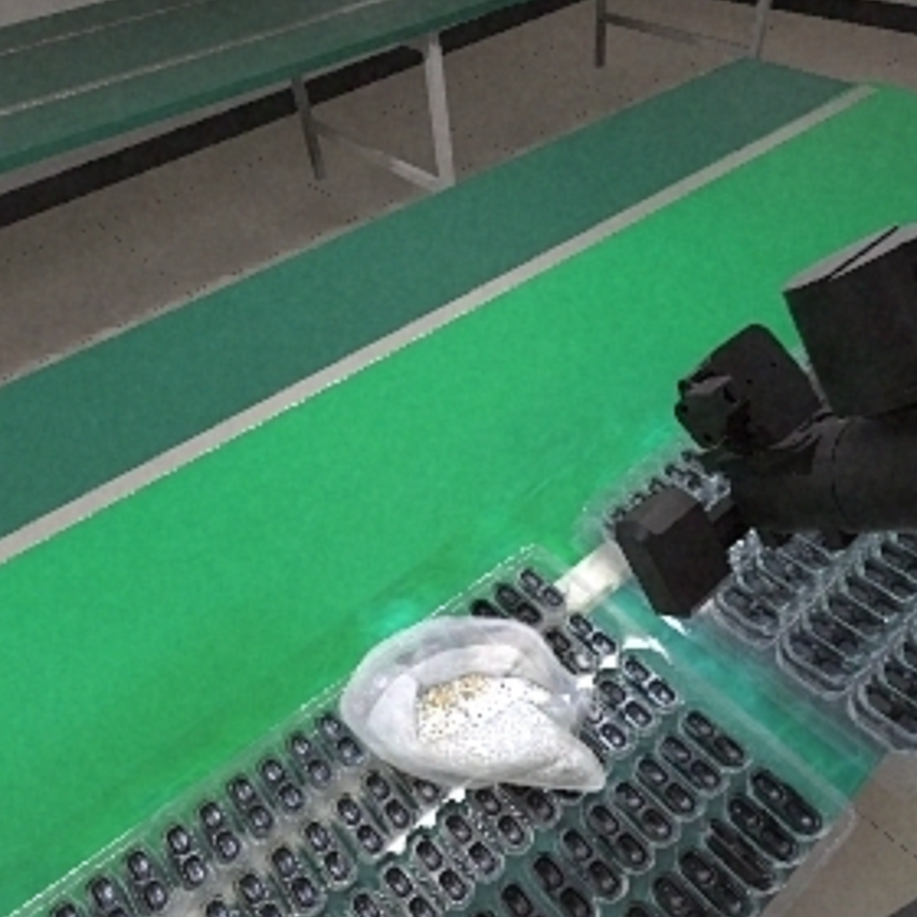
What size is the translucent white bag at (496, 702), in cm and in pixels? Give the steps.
True size: about 21.4 cm
Edge pixels: (341, 699), (589, 705)
Size in the image = sqrt((589 - 341)^2 + (705 - 699)^2) = 248 px
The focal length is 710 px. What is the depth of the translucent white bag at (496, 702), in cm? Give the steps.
Depth = focal length * true size / size in the image = 710 * 21.4 / 248 = 61.3 cm
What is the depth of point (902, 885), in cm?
125.3
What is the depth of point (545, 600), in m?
0.735
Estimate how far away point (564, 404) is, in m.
0.955
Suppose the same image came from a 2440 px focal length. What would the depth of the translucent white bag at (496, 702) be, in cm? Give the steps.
Depth = focal length * true size / size in the image = 2440 * 21.4 / 248 = 210.5 cm
